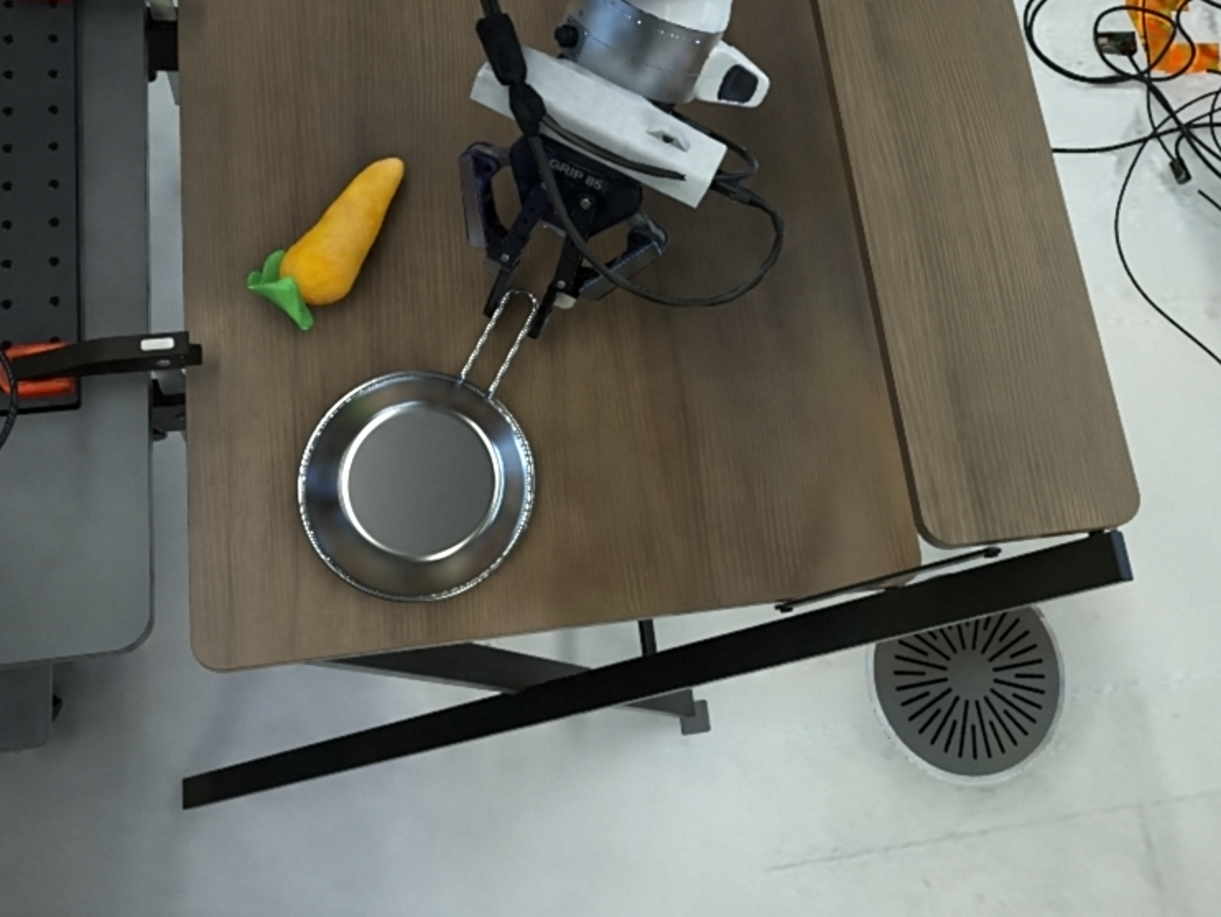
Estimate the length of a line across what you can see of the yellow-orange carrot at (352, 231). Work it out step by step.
True size ≈ 10.8 cm
Edge pixels: (276, 304), (396, 190)
Apparent size = √((396 - 276)² + (304 - 190)²) = 166 px
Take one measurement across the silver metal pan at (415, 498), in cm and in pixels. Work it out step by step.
True size ≈ 13.0 cm
Edge pixels: (393, 373), (508, 554)
Apparent size = √((508 - 393)² + (554 - 373)²) = 214 px
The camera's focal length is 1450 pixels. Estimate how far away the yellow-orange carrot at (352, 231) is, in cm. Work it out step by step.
Distance from the camera = focal length × true size / apparent size = 1450 × 10.8 / 166 = 94.3 cm
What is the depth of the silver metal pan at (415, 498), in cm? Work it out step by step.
Distance from the camera = focal length × true size / apparent size = 1450 × 13.0 / 214 = 88.1 cm
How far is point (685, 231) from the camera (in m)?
0.99
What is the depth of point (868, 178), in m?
0.89
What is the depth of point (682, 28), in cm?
79.8
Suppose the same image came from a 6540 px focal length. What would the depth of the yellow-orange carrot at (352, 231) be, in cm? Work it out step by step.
Distance from the camera = focal length × true size / apparent size = 6540 × 10.8 / 166 = 425.5 cm
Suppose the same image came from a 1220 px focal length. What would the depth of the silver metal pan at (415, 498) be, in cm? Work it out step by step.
Distance from the camera = focal length × true size / apparent size = 1220 × 13.0 / 214 = 74.1 cm
